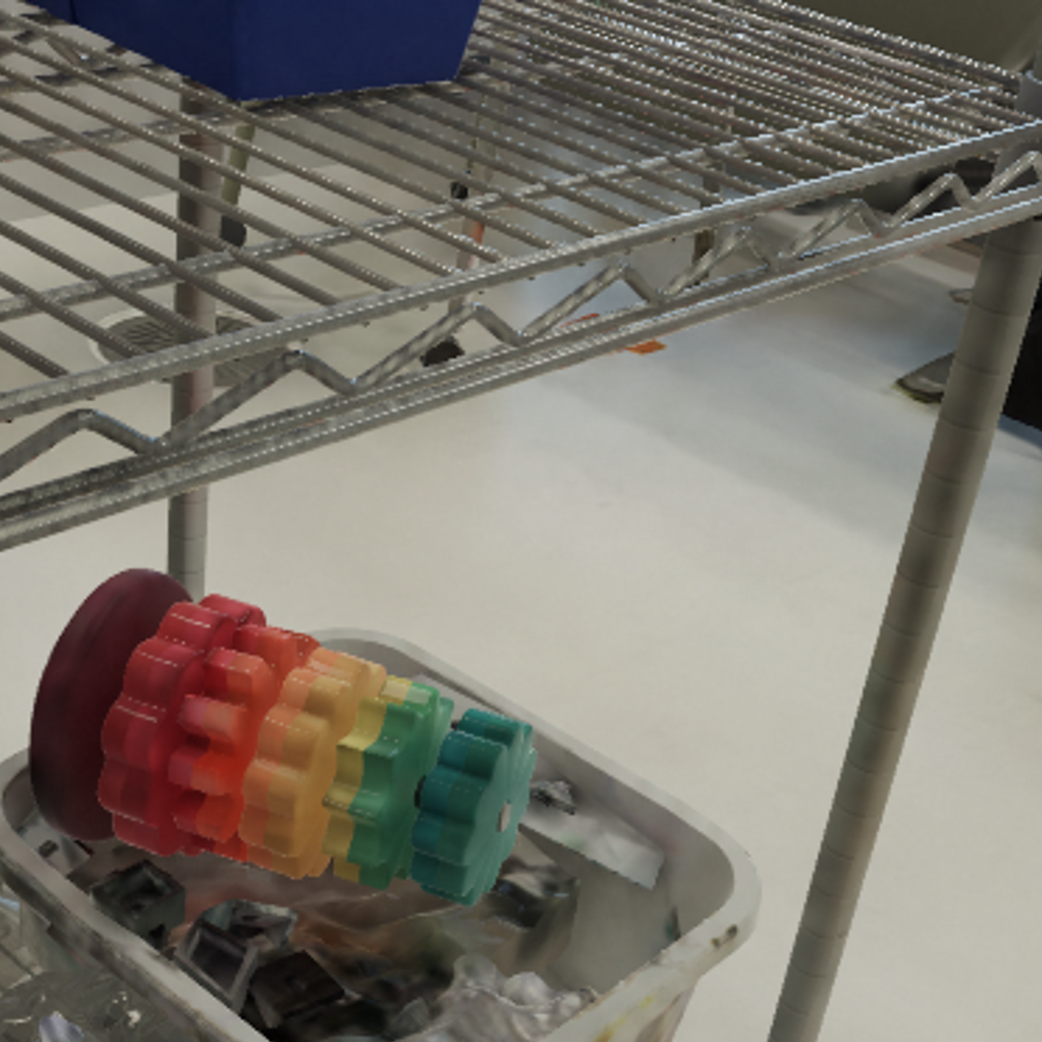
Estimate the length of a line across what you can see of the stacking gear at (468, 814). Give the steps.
Physical size ~ 10.1 cm
Endpoints: (440, 899), (502, 714)
Size in the image = sqrt((502 - 440)**2 + (899 - 714)**2) = 195 px
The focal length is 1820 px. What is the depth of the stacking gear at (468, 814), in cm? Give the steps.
Depth = focal length * physical size / size in the image = 1820 * 10.1 / 195 = 94.3 cm
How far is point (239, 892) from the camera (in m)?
1.019
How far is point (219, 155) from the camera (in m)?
1.047
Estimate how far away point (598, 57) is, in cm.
68.7
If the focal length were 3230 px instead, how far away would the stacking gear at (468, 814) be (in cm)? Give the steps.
Depth = focal length * physical size / size in the image = 3230 * 10.1 / 195 = 167.3 cm
